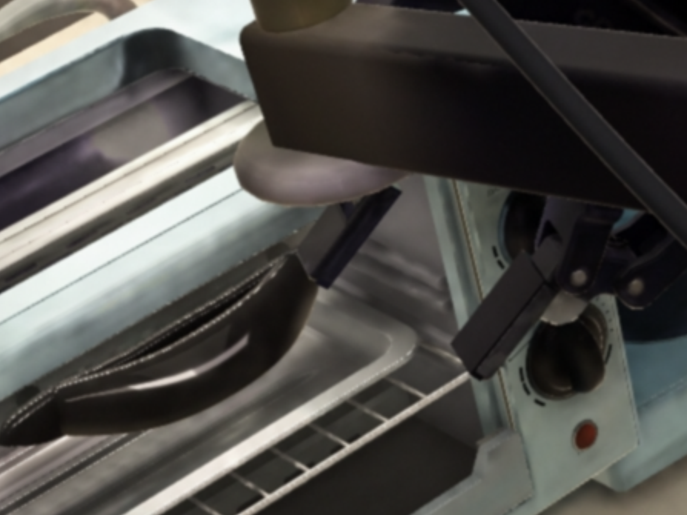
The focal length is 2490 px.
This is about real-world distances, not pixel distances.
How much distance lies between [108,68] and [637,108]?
1.638 ft

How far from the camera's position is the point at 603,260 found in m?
0.75

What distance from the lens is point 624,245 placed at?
74.9 cm

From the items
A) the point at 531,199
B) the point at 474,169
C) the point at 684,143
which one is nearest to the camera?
the point at 684,143

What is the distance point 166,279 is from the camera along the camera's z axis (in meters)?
0.79

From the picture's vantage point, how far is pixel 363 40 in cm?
52.3

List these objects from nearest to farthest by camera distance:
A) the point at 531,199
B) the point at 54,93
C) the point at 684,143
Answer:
1. the point at 684,143
2. the point at 531,199
3. the point at 54,93

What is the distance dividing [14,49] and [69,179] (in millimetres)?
1044

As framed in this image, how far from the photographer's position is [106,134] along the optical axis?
967mm

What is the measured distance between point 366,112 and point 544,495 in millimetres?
418

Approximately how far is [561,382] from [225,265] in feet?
0.53

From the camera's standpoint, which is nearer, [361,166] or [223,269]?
[361,166]

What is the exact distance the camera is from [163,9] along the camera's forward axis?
0.96m

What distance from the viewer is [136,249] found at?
31.54 inches

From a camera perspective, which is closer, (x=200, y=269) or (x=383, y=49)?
(x=383, y=49)

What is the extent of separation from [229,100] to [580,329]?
0.17 metres

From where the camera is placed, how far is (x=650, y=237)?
2.524 ft

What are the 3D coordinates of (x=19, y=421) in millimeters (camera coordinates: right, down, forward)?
(-99, 50, 759)

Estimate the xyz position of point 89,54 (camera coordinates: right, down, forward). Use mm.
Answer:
(-96, -77, 944)

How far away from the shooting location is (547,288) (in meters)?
0.75

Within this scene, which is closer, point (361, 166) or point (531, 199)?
point (361, 166)

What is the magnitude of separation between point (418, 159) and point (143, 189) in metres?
0.37

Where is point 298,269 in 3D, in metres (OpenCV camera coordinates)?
(-0.014, 0.004, 0.800)
